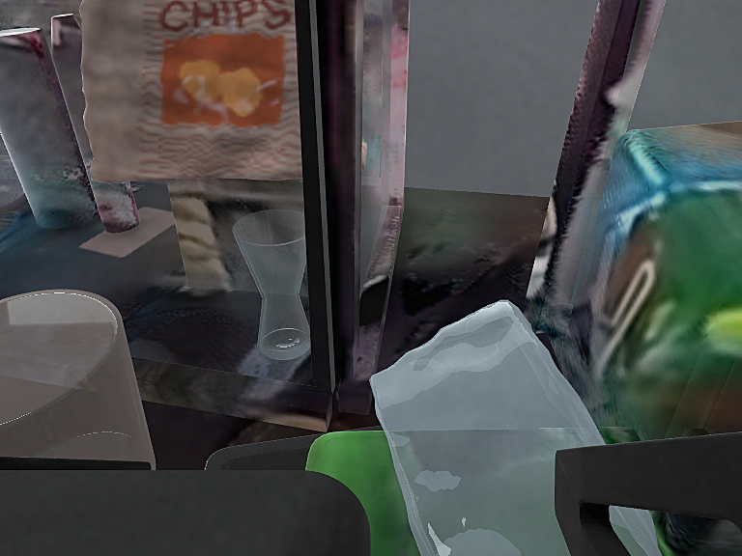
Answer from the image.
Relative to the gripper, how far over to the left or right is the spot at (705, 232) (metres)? right 0.118 m
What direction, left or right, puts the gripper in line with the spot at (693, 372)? right
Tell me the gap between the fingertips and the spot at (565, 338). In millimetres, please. 238 mm
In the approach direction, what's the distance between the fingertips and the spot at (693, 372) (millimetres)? 78 mm
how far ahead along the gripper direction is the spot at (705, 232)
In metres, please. 0.071 m
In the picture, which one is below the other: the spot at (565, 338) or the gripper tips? the gripper tips
